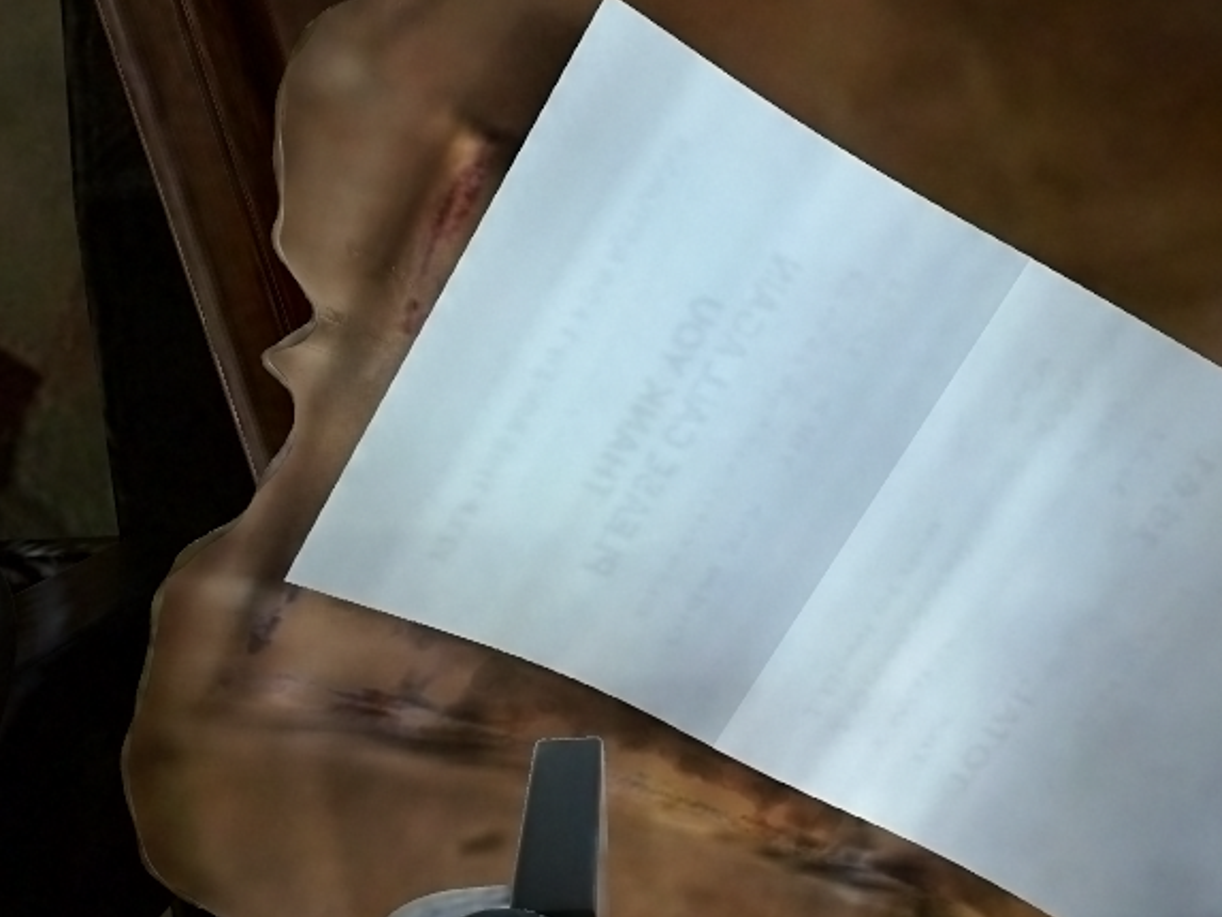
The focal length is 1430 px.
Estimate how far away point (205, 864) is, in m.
0.18
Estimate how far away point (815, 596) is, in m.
0.19
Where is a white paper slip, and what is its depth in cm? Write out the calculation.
Position in the image: (988, 493)
Endpoints: (769, 776), (1049, 267)
Size in the image = sqrt((1049 - 769)^2 + (776 - 267)^2) = 581 px
Physical size ≈ 7.9 cm
Depth = focal length * physical size / size in the image = 1430 * 7.9 / 581 = 19.4 cm
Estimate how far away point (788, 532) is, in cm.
19.1
